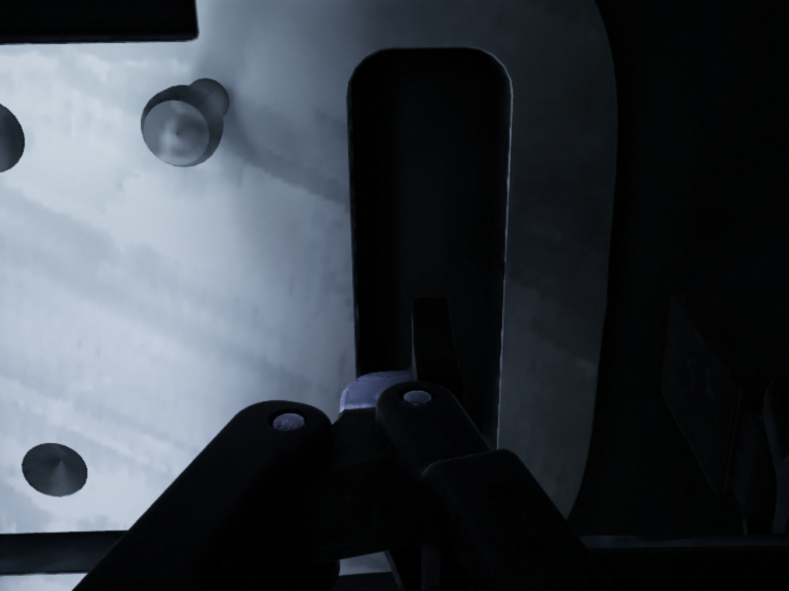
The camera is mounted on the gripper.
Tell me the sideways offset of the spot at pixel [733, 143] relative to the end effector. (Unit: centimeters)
3.7 cm right

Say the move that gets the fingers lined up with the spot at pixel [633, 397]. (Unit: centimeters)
2.3 cm right; 2.5 cm down

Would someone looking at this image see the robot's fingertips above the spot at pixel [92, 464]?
yes

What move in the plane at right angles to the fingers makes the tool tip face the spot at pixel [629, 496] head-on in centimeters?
2.5 cm right; 5.3 cm down

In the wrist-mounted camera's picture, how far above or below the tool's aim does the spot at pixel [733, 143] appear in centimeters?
3.4 cm up

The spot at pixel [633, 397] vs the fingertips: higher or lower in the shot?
lower

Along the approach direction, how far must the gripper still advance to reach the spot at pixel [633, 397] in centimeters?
approx. 1.8 cm

